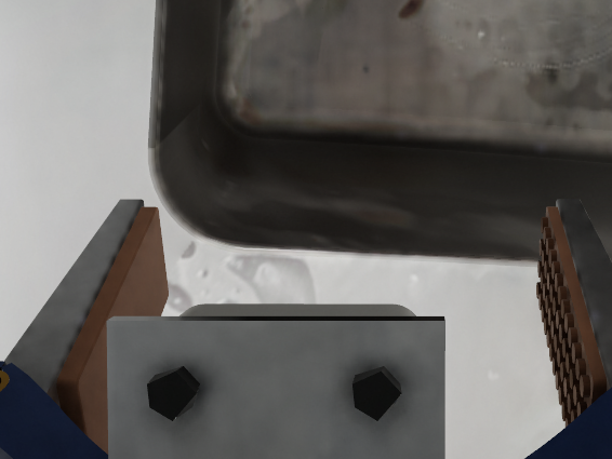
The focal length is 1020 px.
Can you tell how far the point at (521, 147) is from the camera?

68.0 cm.

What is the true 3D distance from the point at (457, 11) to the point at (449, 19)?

0.8 cm.

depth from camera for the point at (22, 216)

38.4 cm.

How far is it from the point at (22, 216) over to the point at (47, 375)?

24.6 cm.

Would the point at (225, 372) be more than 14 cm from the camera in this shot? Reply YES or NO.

NO.

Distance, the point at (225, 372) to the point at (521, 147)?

62.0 cm.

